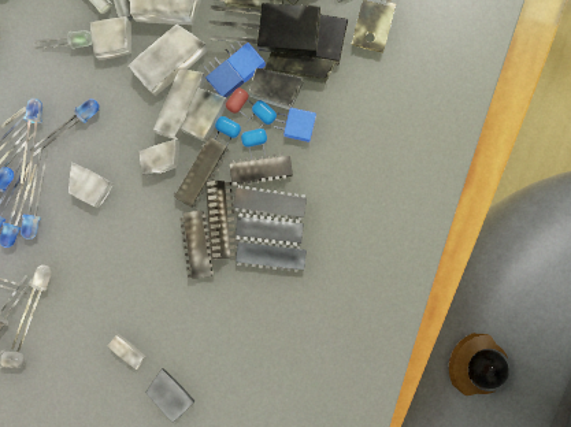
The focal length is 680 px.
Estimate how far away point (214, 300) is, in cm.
24.6
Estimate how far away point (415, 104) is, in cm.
24.5
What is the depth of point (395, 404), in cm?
24.2
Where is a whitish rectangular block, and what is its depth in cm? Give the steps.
Pixel: (170, 108)
Endpoints: (164, 136), (194, 71)
Size in the image = √((194 − 164)² + (136 − 71)²) = 72 px
Actual size ≈ 2.6 cm
Distance from the camera = focal length × actual size ÷ size in the image = 680 × 2.6 ÷ 72 = 24.6 cm
